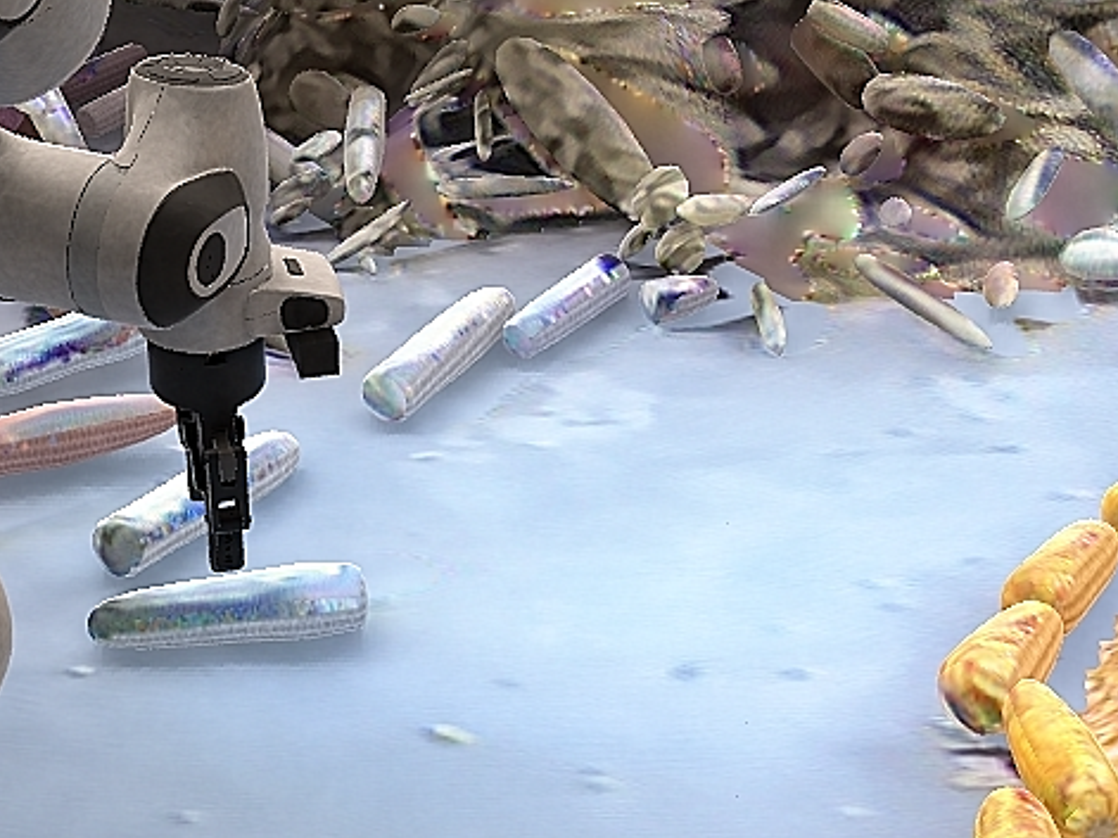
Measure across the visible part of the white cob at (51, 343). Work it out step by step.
True span ≈ 4.5 cm
Edges: (45, 322), (62, 377)
Apparent span = √((62 - 45)² + (377 - 322)²) = 58 px
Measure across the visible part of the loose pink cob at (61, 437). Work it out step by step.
True span ≈ 4.7 cm
Edges: (53, 403), (68, 465)
Apparent span = √((68 - 53)² + (465 - 403)²) = 64 px
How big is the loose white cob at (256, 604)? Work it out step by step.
True span ≈ 18.9 cm
Edges: (87, 620), (367, 595)
Apparent span = √((367 - 87)² + (620 - 595)²) = 281 px
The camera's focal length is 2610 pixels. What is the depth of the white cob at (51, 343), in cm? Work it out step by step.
Depth = focal length × true span / apparent span = 2610 × 4.5 / 58 = 202.5 cm
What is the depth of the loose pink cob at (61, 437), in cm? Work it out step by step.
Depth = focal length × true span / apparent span = 2610 × 4.7 / 64 = 191.7 cm
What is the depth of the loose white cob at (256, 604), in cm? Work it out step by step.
Depth = focal length × true span / apparent span = 2610 × 18.9 / 281 = 175.5 cm
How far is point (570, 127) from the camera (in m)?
2.29
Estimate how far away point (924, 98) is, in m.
2.29
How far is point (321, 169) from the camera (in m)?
2.33
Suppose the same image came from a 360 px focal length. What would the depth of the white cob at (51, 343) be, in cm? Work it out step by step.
Depth = focal length × true span / apparent span = 360 × 4.5 / 58 = 27.9 cm
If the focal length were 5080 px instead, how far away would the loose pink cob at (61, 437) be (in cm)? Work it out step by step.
Depth = focal length × true span / apparent span = 5080 × 4.7 / 64 = 373.1 cm
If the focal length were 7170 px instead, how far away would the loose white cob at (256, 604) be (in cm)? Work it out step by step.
Depth = focal length × true span / apparent span = 7170 × 18.9 / 281 = 482.3 cm
